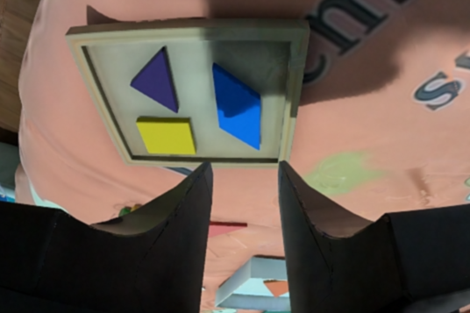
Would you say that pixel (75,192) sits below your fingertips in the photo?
Yes
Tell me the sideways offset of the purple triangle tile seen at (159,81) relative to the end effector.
0.040 m left
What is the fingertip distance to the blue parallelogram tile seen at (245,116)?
0.033 m
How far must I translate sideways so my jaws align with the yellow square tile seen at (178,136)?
0.038 m left
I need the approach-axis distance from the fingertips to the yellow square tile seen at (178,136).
0.033 m
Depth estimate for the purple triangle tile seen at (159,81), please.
0.152 m
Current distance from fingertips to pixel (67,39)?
0.095 m
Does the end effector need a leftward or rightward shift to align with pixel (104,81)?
Left
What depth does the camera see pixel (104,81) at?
0.157 m
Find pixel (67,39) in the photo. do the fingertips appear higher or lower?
Lower
